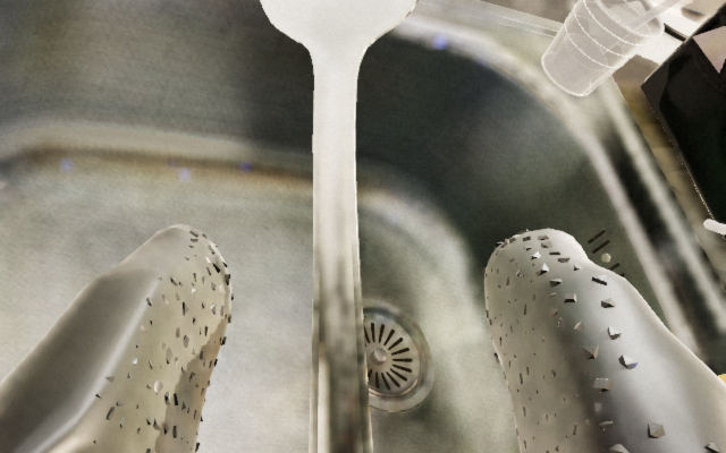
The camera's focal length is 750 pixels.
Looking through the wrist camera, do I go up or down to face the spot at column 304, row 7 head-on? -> up
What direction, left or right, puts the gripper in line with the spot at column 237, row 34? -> left
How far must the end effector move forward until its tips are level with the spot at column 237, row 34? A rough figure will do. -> 17 inches
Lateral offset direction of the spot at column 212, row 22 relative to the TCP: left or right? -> left
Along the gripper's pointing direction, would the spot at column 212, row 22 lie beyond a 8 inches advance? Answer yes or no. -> yes
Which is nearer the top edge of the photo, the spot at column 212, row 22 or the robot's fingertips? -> the spot at column 212, row 22
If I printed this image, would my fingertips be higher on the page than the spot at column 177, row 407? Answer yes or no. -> yes
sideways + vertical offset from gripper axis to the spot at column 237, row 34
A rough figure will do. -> 3 inches to the left, then 3 inches down
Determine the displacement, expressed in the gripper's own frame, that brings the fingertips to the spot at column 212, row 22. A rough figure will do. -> 4 inches to the left, then 2 inches down, then 17 inches forward
